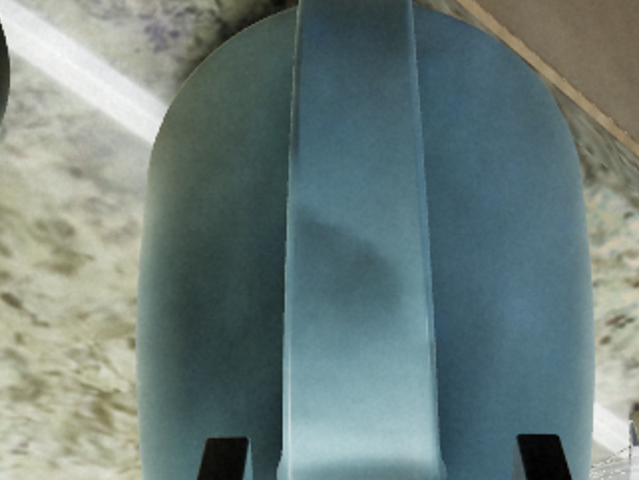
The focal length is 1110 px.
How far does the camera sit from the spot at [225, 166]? Around 27.2 centimeters.
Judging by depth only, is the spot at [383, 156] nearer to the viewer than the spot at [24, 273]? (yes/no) Yes.
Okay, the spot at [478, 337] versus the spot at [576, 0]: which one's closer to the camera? The closer one is the spot at [478, 337].
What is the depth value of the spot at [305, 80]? It's roughly 20.3 centimeters from the lens.
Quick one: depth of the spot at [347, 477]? I'd say 21.0 centimeters.
